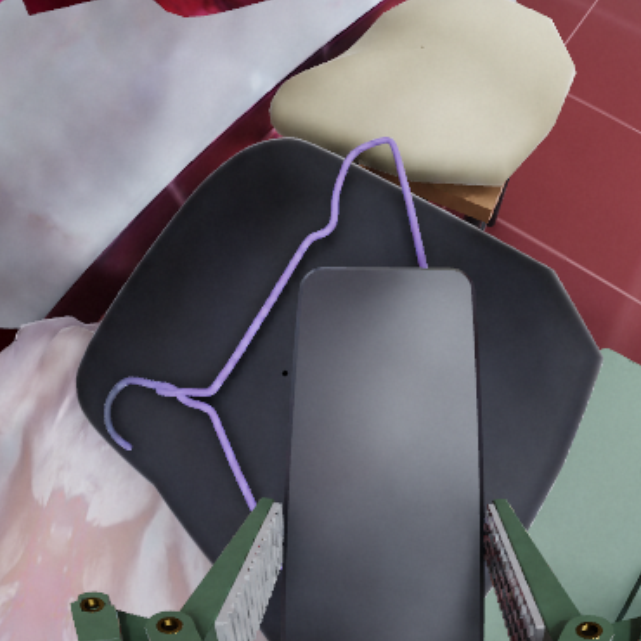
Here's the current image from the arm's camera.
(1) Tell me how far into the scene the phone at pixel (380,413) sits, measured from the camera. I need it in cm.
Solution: Its depth is about 17.6 cm.
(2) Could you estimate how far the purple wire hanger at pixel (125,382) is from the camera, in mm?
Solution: 354 mm or so.
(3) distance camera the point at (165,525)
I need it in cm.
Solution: The depth is 41.5 cm.
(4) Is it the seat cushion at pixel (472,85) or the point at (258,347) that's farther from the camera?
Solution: I think the seat cushion at pixel (472,85).
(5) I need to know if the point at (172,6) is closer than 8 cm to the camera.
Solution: No.
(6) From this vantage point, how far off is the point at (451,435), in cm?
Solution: I'd say 17.0 cm.
